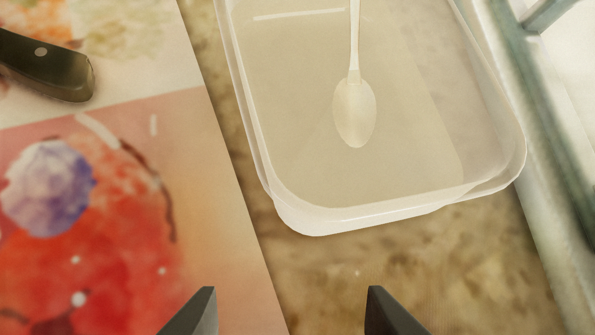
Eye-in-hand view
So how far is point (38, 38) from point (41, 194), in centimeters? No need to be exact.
approximately 9cm
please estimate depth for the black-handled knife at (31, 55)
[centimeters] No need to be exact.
approximately 22cm
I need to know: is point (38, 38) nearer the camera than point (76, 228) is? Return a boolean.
false
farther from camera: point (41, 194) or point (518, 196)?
point (518, 196)
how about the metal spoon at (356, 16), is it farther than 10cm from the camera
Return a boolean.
true
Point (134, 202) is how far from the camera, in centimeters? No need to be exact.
approximately 20cm
